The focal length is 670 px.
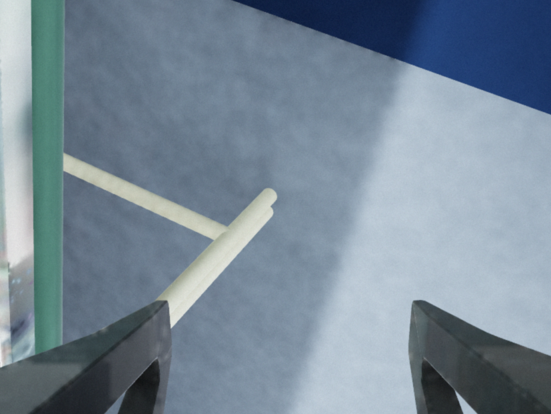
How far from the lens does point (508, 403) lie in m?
0.09

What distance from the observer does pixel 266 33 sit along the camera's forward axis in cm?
104.5

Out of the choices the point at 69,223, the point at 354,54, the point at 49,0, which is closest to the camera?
the point at 49,0

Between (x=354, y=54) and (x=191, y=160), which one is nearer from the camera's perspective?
(x=354, y=54)

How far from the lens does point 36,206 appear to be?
337 millimetres

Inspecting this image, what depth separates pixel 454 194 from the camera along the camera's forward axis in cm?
103.7

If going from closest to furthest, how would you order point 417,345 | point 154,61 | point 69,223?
point 417,345 → point 154,61 → point 69,223

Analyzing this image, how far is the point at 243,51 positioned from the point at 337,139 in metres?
0.21

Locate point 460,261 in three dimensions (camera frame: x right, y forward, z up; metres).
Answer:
(0.300, 1.088, -0.089)

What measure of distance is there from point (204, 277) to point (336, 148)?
0.967ft

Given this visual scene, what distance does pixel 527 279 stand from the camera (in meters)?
1.05

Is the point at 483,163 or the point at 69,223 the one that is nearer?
the point at 483,163

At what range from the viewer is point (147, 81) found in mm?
1188

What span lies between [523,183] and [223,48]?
0.51 meters

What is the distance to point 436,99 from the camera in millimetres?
978

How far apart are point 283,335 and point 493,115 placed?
61.8 cm

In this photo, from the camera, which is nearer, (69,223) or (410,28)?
(410,28)

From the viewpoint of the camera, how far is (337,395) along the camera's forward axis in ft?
4.43

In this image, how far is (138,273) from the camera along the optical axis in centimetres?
143.6

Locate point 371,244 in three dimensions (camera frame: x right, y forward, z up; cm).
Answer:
(16.4, 114.7, -6.4)

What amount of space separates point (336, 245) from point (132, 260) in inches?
18.85

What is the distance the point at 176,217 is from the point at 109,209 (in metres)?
0.35

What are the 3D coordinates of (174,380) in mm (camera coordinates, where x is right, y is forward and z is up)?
(-232, 1555, -397)
